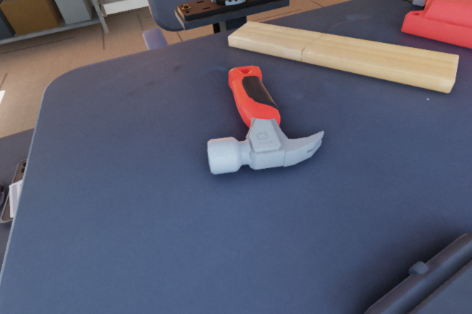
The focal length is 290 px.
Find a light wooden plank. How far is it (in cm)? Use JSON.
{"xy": [415, 74], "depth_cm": 31.4}
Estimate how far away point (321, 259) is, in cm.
19.4
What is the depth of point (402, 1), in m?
0.508
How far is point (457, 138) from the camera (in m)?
0.262
